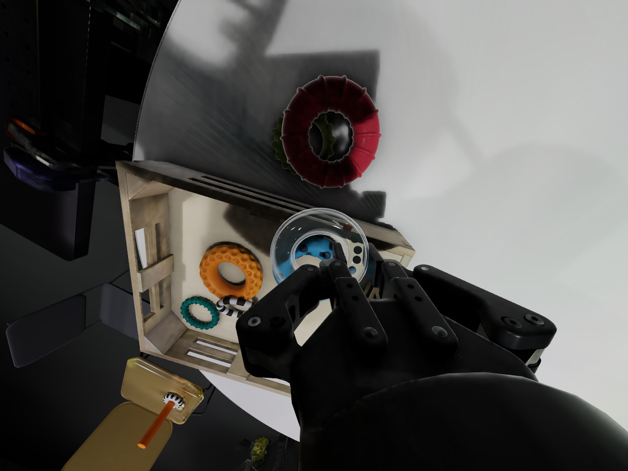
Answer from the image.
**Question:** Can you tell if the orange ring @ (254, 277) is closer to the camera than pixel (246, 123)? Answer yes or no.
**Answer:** no

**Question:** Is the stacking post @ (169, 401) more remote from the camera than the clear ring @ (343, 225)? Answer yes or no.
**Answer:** yes

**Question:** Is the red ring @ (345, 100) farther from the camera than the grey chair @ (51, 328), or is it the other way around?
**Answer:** the grey chair

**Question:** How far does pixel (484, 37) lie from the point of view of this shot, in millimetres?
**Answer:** 161 mm

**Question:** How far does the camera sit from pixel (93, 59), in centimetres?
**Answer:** 22.5 cm

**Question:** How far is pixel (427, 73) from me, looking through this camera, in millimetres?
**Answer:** 174 mm

